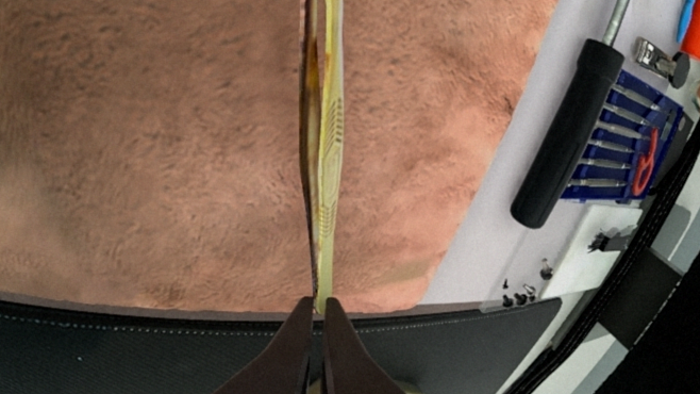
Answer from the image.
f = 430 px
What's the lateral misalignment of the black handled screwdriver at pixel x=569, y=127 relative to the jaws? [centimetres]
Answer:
9.6 centimetres to the right, more or less.
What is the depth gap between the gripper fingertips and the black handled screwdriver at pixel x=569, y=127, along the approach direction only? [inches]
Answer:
Close to 2.3 inches.
